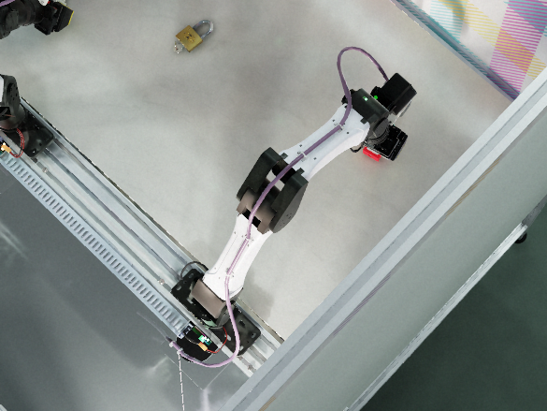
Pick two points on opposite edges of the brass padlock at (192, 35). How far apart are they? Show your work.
Actual size ~ 8.1 cm
Edges: (182, 44), (210, 21)
Size in pixels = sqrt((210 - 182)**2 + (44 - 21)**2) = 36 px
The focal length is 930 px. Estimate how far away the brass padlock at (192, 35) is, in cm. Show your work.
Depth = focal length * actual size / size in pixels = 930 * 8.1 / 36 = 209.2 cm
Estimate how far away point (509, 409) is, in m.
2.599
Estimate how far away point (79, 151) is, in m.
1.992
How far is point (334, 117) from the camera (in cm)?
162.3
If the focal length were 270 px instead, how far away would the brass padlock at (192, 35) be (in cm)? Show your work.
Depth = focal length * actual size / size in pixels = 270 * 8.1 / 36 = 60.8 cm
